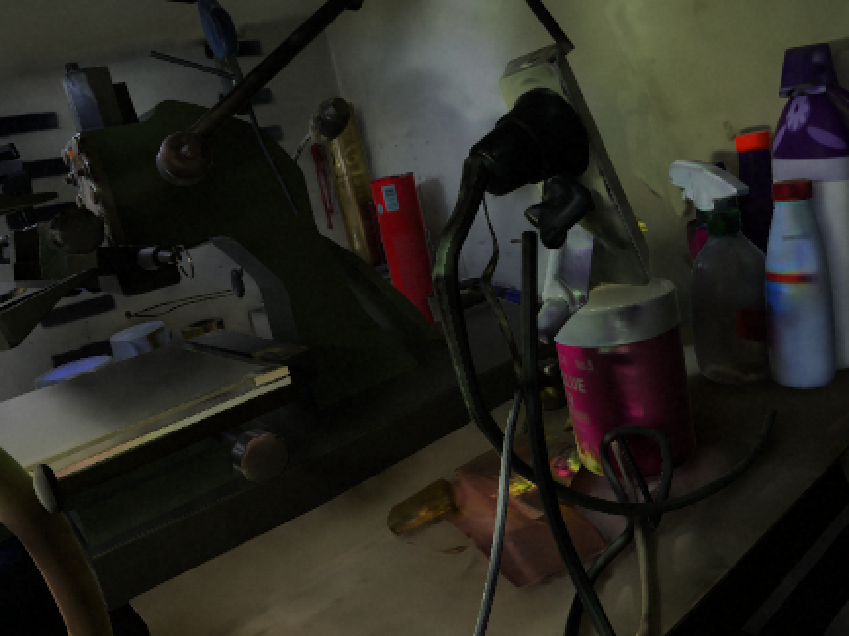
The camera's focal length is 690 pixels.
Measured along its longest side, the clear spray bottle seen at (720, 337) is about 13.5 centimetres.
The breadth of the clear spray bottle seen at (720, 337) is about 6.7 centimetres.
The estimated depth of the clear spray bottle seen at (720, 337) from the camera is 61.9 centimetres.
